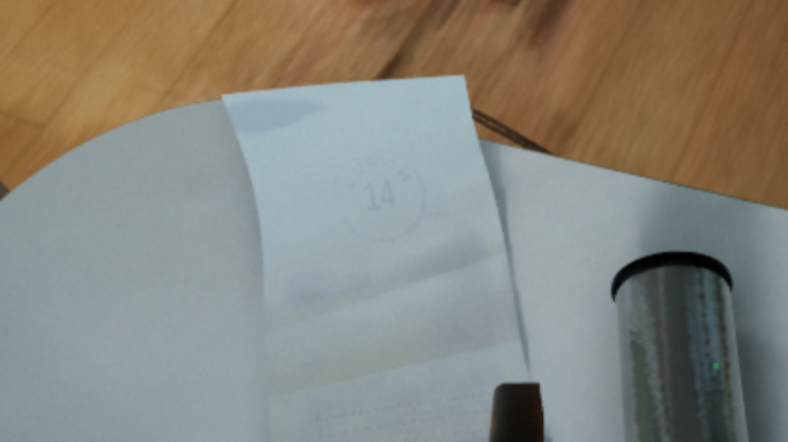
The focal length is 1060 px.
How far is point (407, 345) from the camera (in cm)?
31.7
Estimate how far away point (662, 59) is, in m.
1.309
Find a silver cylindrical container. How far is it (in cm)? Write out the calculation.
Position in the image: (681, 429)
Opposite edges: (622, 425), (744, 416)
Size in the image = sqrt((744 - 622)**2 + (425 - 416)**2) = 122 px
Real size ~ 3.1 cm
Distance = focal length * real size / size in the image = 1060 * 3.1 / 122 = 26.9 cm
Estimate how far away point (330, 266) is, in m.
0.335
